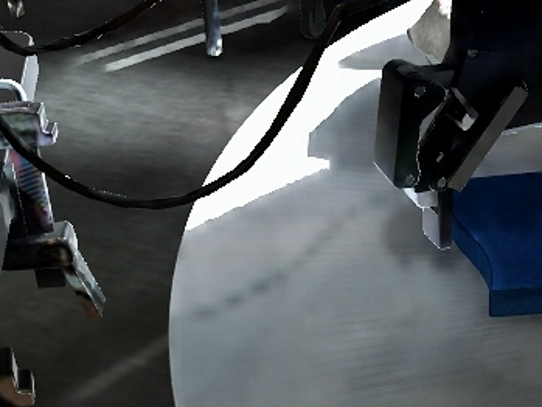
> Which is the far one, pixel (232, 348) or pixel (410, 55)? Tell me briefly.
Pixel (410, 55), it's more distant.
> Guess how far pixel (437, 351) is from the lens. Report lengths in centimetres. Tell me briefly.
Somewhere near 57.3 centimeters.
> How far does the camera sit from pixel (420, 55), in centimetres? Tell me briefly.
Around 85.5 centimeters.
> which one closer to camera, pixel (340, 118) or pixel (0, 219)? Tell me briefly.
It's pixel (0, 219).
> Camera distance of pixel (385, 212), in centimetres? Tell me briefly.
68.2 centimeters, roughly.
